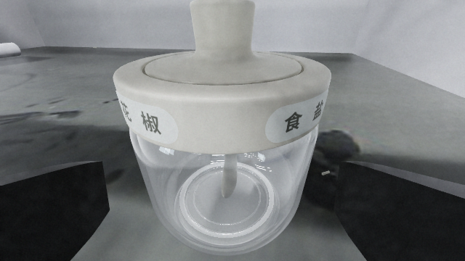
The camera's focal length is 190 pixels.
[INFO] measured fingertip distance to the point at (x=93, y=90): 32cm
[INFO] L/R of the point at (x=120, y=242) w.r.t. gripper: Left
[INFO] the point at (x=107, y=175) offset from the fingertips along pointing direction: 6cm
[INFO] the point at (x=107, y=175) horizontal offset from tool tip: Left: 9cm
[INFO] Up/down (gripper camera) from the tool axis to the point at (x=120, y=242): Down
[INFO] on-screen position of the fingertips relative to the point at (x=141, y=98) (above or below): Below
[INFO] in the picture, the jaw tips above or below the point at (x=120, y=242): Above
